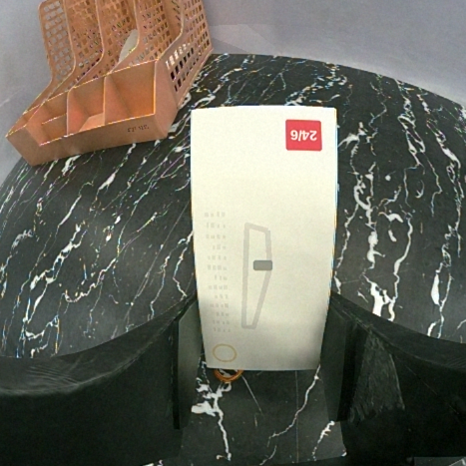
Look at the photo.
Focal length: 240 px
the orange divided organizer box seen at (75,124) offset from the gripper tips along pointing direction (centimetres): 25.5
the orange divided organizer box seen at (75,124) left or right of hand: left
